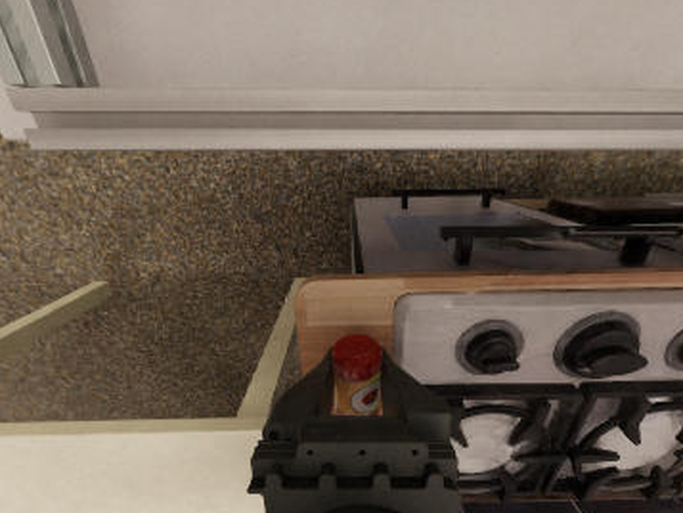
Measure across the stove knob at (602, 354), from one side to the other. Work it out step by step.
Actual size ≈ 3.7 cm
Edges: (592, 323), (610, 376)
Apparent size = √((610 - 592)² + (376 - 323)²) = 56 px
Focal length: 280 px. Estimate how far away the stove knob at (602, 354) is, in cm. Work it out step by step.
Depth = focal length · actual size / apparent size = 280 · 3.7 / 56 = 18.5 cm
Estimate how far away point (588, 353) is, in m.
0.195
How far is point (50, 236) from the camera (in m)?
0.706
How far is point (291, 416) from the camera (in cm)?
12.3
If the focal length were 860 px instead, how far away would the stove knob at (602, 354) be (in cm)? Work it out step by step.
Depth = focal length · actual size / apparent size = 860 · 3.7 / 56 = 56.8 cm
